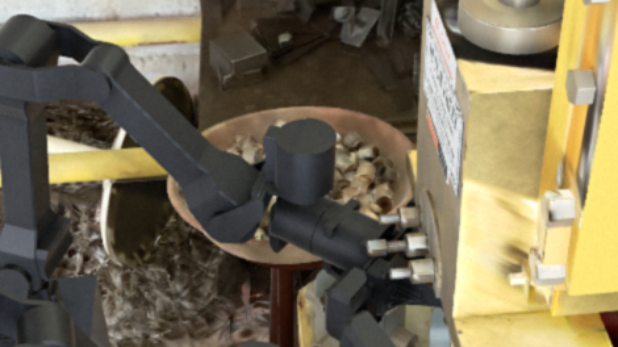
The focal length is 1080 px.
quick q: the small grey plate at (342, 28) farther from cam than point (320, 230)? Answer yes or no.
Yes.
whats closer to the camera the steel block at (239, 54) or point (264, 225)
Reply in plain English.
Point (264, 225), by the look of it.
Which one is more in the foreground, point (464, 126) or point (126, 72)? Reply in plain English.
It looks like point (464, 126) is nearer.
